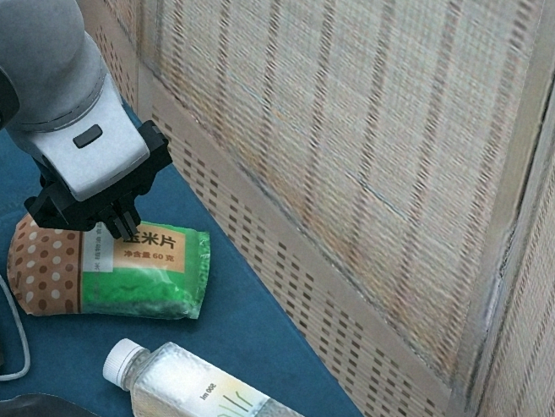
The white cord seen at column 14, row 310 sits 4.4 feet from the camera.
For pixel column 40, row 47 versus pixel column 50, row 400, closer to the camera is pixel column 40, row 47.
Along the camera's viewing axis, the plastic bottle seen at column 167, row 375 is 4.1 feet out.
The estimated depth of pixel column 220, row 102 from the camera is 5.5 feet.
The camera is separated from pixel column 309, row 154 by 5.3 feet.
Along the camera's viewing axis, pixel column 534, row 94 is 4.4 feet out.
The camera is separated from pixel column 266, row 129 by 5.4 feet.
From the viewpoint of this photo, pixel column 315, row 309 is 5.8 feet away.
